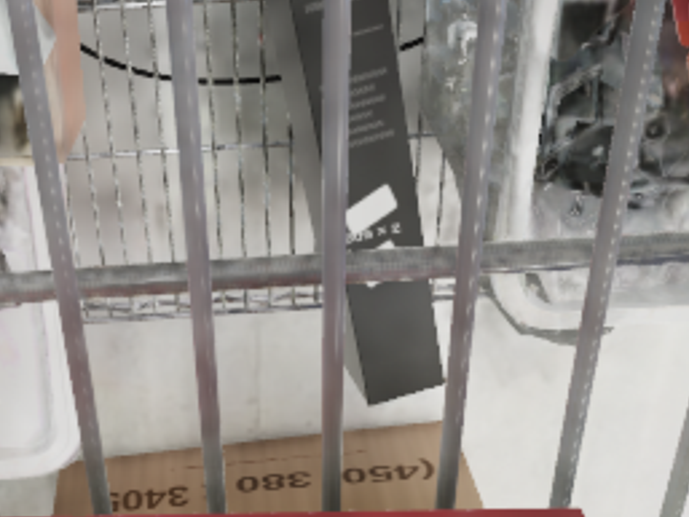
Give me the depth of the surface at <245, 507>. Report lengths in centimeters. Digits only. 99
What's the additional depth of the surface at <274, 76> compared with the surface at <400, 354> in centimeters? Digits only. 14
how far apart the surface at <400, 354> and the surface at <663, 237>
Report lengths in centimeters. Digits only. 58
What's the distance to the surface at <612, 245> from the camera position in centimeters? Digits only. 15
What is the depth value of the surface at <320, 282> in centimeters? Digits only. 15
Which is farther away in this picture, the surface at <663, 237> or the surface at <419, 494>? surface at <419, 494>
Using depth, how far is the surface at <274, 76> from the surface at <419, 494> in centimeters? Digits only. 44
